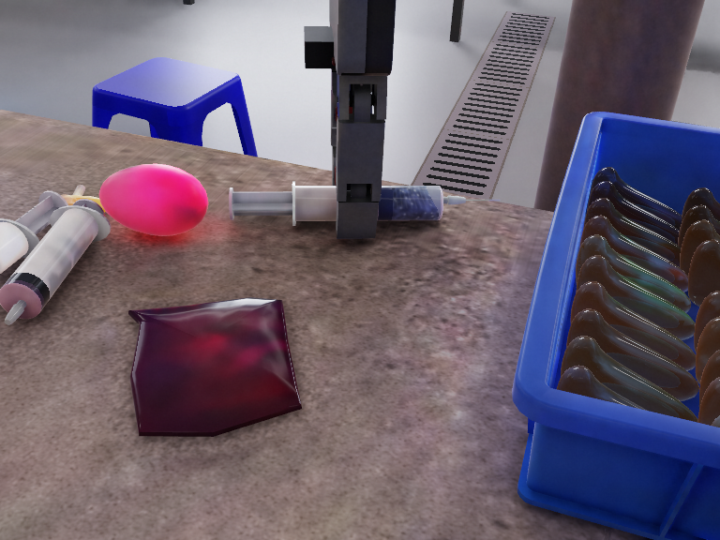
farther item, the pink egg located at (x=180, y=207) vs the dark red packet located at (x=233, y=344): The pink egg.
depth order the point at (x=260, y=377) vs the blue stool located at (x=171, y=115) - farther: The blue stool located at (x=171, y=115).
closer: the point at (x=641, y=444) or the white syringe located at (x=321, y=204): The point at (x=641, y=444).
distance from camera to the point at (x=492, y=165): 240.9 centimetres.
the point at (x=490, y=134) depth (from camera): 259.8 centimetres.
